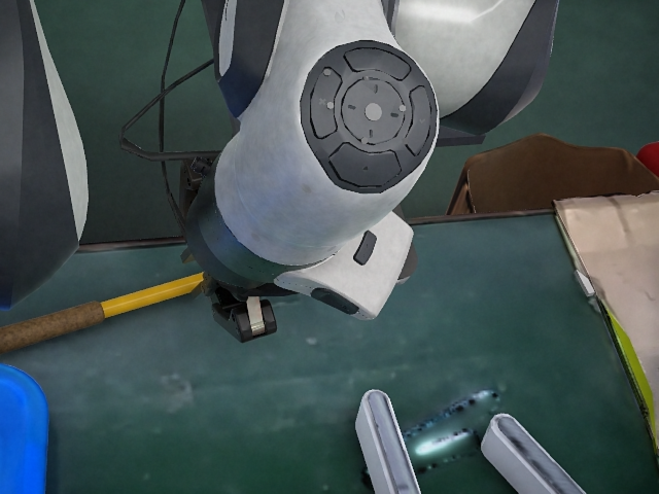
Prompt: Tell me if the hammer @ (49, 321) is farther away than the spot at (186, 99).
Response: Nope

Prompt: Less than 1000 millimetres from the camera: is that where the dryer @ (369, 436) is?
Response: Yep

Prompt: Which one is closer to the lens, the spot at (404, 278) or the spot at (646, 408), in this image? Use a full sentence.
Response: Of the spot at (404, 278) and the spot at (646, 408), the camera is closer to the spot at (404, 278).

Prompt: Camera distance of the spot at (257, 237)? Use a full sentence.
Response: The spot at (257, 237) lies at roughly 620 millimetres from the camera.

Prompt: how far is the dryer @ (369, 436) from the spot at (117, 14) in real life
Use a full sentence.
Response: Measured point to point, the spot at (117, 14) and the dryer @ (369, 436) are 1480 millimetres apart.

Prompt: Please report the distance between the lens and the spot at (140, 182). Use a full sentence.
Response: The distance from the camera to the spot at (140, 182) comes out to 1897 millimetres.

Prompt: Camera-to-spot at (117, 14) range? Use a full sentence.
Response: The estimated depth of the spot at (117, 14) from the camera is 2112 millimetres.

